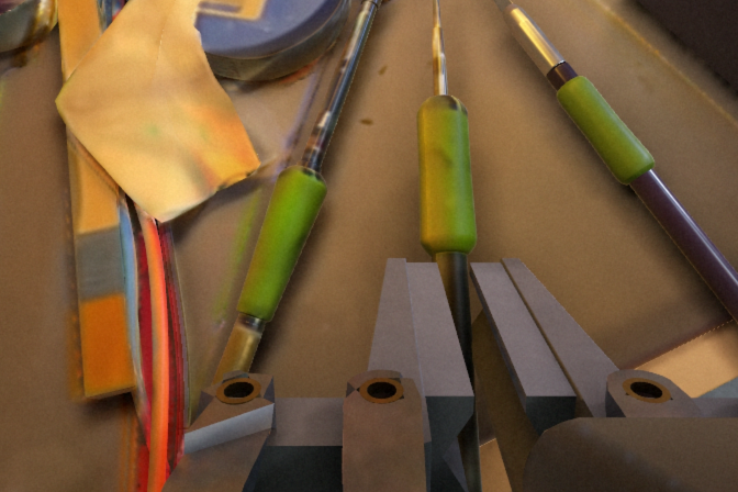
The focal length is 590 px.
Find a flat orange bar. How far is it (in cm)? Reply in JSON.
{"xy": [90, 241], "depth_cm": 16.0}
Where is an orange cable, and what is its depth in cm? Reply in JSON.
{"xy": [159, 423], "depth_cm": 13.4}
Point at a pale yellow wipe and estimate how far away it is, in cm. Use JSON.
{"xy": [180, 130], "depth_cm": 16.6}
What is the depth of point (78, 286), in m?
0.155
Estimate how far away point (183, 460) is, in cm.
6.8
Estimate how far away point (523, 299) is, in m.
0.120
